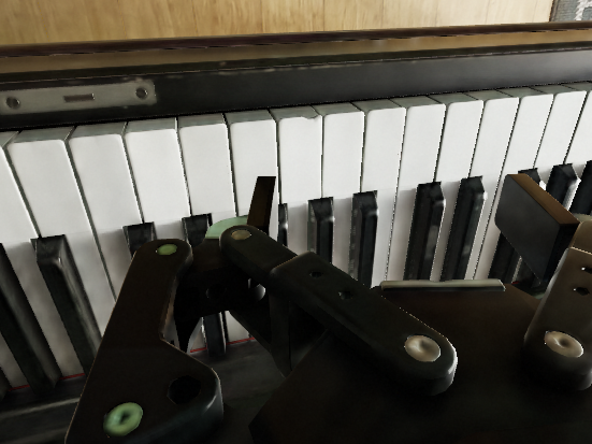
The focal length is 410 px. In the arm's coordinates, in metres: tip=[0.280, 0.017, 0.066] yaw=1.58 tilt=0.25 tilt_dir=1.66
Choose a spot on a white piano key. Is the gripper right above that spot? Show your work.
White piano key: at (569, 112)
Where the gripper would land: (336, 142)
Offset right in the image ≈ 0.150 m
Offset up in the image ≈ 0.006 m
Image right, in the arm's axes = (cos(yaw), sin(yaw)) = (cos(1.58), sin(1.58)) = (-0.009, 1.000)
Image up, in the arm's axes = (-sin(yaw), cos(yaw)) = (-1.000, -0.009)
Move = offset right × image right + offset up × image up = 0.150 × (-0.009, 1.000) + 0.006 × (-1.000, -0.009) = (-0.007, 0.150) m
Target = tip + move = (0.280, 0.017) + (-0.007, 0.150) = (0.273, 0.167) m
Length of the move = √((-0.007)² + 0.150²) = 0.150 m
Lined up (within 0.02 m)? 0.150 ≥ 0.02, so no
